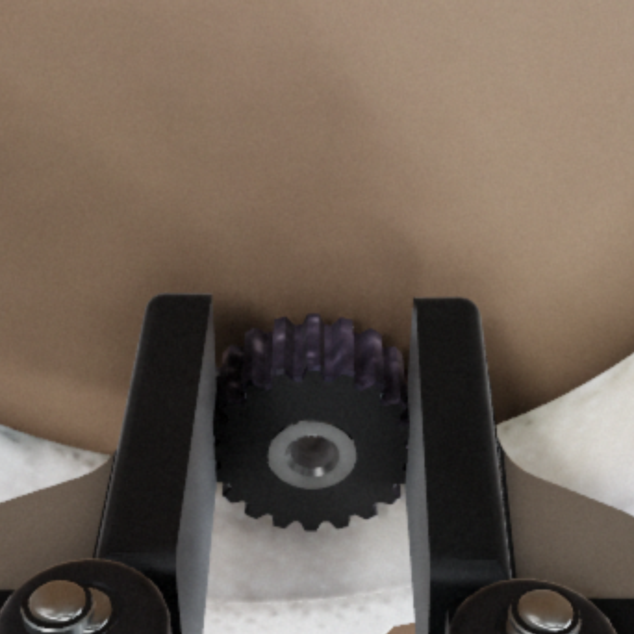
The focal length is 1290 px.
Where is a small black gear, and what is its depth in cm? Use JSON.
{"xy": [291, 401], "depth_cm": 12.7}
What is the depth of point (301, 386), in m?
0.126
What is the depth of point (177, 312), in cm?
12.0
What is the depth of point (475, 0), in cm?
11.6
